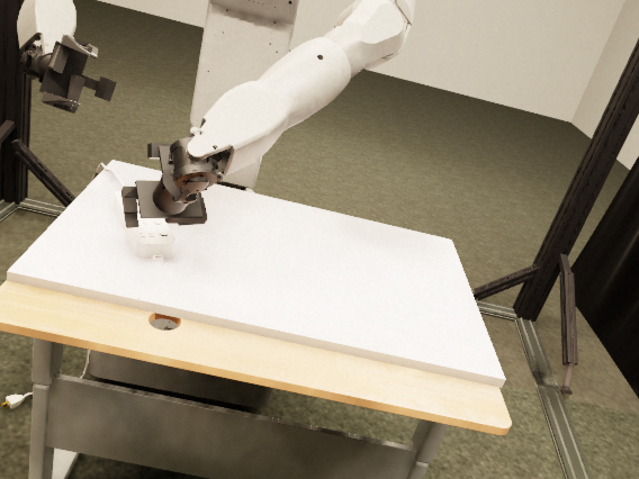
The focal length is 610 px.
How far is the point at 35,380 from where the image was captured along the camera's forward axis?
1097mm

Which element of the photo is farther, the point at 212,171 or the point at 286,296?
the point at 286,296

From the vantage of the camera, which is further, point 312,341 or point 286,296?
point 286,296

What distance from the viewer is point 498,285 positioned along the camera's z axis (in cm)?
245.1

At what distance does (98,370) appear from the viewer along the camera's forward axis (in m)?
1.564

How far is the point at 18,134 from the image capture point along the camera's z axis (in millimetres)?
2177

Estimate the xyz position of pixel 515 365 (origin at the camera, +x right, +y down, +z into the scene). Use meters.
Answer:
(0.710, 0.458, 2.220)

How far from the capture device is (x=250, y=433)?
115.8cm

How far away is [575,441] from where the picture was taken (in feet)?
6.229

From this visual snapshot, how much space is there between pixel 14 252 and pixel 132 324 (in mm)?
1382

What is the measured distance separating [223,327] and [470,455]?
43.20 inches

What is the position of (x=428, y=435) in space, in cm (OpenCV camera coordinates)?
(20.1, 36.5, 114.0)

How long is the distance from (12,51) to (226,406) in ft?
4.569

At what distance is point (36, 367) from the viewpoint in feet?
3.554

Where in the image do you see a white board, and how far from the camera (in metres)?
(290, 246), 1.213 metres

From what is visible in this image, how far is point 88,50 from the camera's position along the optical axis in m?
1.164

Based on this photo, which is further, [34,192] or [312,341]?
[34,192]

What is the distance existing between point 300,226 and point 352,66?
394 millimetres
